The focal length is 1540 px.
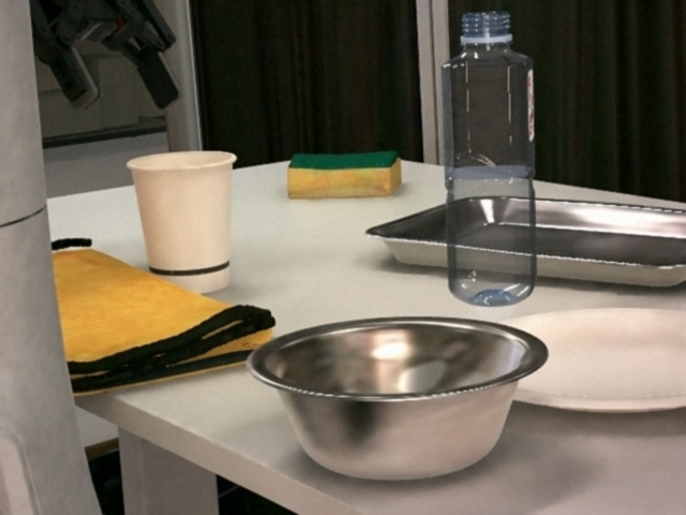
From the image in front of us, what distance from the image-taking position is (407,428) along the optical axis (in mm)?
655

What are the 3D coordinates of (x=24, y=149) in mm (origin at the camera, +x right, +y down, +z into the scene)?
(-98, -33, 475)

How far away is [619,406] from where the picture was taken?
72.1 cm

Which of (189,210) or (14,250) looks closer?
(14,250)

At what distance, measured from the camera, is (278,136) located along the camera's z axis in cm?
202.8

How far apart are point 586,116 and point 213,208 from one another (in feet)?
1.855

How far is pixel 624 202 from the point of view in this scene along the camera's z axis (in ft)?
4.221

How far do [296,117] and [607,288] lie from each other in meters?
1.008

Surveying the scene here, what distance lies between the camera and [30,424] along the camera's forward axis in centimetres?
46.7

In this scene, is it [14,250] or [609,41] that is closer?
[14,250]

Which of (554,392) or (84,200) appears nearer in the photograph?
(554,392)

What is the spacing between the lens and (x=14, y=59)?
1.533 feet

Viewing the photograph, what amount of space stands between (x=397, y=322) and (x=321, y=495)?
121 mm

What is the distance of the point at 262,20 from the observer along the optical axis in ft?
6.621

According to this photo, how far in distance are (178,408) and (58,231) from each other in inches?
20.48

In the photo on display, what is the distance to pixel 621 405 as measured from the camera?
721 mm

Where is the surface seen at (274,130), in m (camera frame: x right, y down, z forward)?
(-0.090, -0.168, 2.035)
